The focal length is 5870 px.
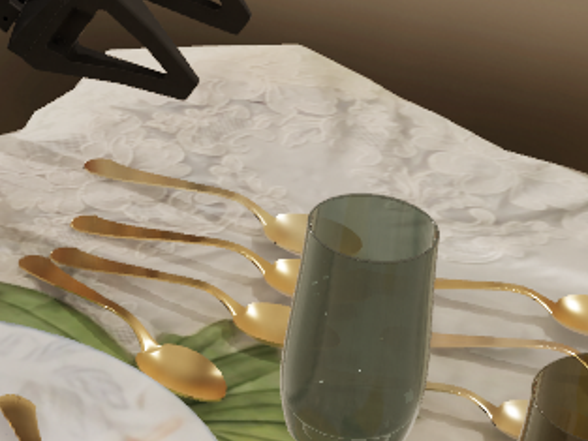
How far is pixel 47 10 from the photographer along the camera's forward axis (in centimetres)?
280.0

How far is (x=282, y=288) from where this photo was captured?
2843 millimetres

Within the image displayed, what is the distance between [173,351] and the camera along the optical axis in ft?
9.11

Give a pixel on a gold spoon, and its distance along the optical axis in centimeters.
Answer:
(286, 282), 284.9 centimeters

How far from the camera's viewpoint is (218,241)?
285.2 centimetres

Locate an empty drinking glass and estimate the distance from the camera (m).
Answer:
[376, 243], 2.724 m

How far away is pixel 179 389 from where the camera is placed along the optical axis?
2.76 m

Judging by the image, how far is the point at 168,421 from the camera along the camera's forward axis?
2705 mm

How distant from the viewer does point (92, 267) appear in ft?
9.31
